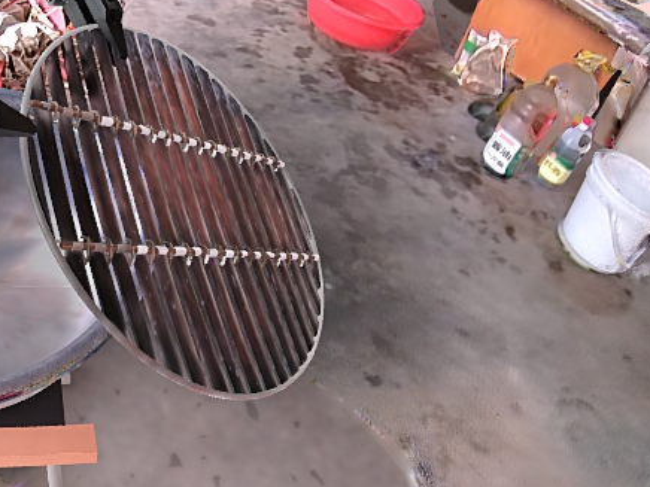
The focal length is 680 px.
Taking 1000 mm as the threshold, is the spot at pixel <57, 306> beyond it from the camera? nope
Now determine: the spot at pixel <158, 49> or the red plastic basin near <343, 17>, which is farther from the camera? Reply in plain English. Farther: the red plastic basin near <343, 17>
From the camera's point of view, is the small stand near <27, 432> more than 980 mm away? nope
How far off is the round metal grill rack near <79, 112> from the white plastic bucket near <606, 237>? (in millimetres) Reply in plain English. 1352 mm
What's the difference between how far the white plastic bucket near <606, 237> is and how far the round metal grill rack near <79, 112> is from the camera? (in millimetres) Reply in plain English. 1094 mm, approximately.
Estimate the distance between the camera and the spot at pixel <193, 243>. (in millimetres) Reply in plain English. About 420 mm.
